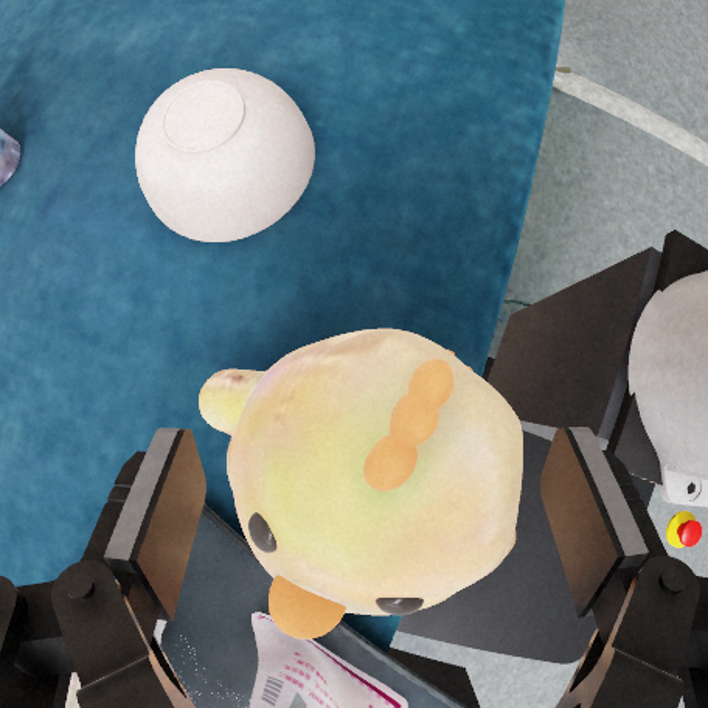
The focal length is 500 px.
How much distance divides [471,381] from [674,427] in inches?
8.36

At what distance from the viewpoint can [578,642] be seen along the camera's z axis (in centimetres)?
86.2

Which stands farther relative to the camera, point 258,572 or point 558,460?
point 258,572

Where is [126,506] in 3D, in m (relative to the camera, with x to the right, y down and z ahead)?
(-0.042, 0.028, 0.083)

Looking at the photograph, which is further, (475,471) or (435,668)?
(435,668)

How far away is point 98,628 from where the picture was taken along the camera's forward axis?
6.1 centimetres

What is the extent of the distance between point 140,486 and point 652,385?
11.42 inches

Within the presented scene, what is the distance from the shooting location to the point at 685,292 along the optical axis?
0.269m

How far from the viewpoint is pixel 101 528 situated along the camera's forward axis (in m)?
0.083

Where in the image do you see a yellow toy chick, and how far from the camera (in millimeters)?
(385, 419), 111 millimeters

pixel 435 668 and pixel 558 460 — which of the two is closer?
pixel 558 460

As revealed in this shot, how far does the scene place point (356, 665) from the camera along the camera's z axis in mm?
283

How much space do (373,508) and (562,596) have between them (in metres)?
0.982

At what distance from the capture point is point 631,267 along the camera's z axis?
1.083 ft

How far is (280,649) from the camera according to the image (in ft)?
0.820

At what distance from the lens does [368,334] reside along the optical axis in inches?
5.35

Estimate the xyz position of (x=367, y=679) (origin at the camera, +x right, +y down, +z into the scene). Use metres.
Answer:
(0.008, 0.211, 0.278)

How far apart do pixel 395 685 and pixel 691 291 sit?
321mm
